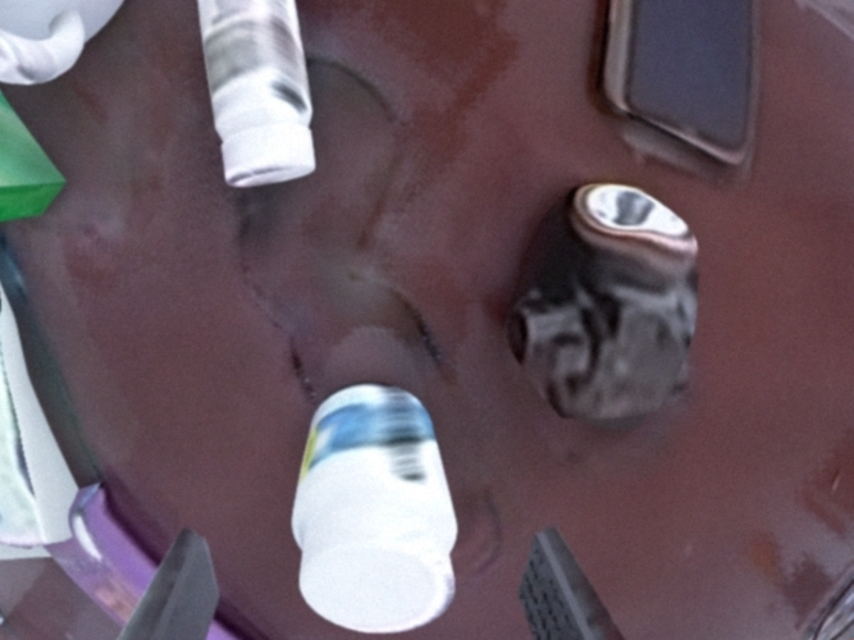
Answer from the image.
Centering the claw on the black smartphone means moving it 13.3 centimeters to the right and 17.5 centimeters up.
The move that takes the tool tip to the large white pill bottle at (397,448), in its own frame, is 0.8 centimeters to the right, 2.2 centimeters up and 2.8 centimeters forward.
Measured along the approach axis, the fingertips are short of the small white pill bottle at (242,96) by 4.2 centimeters.
To aim the arm at point (645,269), jog it 8.4 centimeters to the right and 7.1 centimeters up.
The forward distance from the fingertips along the approach axis to point (645,269) is 3.7 centimeters.
The forward offset of the black smartphone from the gripper's fingertips along the gripper's axis is 6.4 centimeters.
To point right at the small white pill bottle at (242,96), the image-frame shift for the gripper is up.
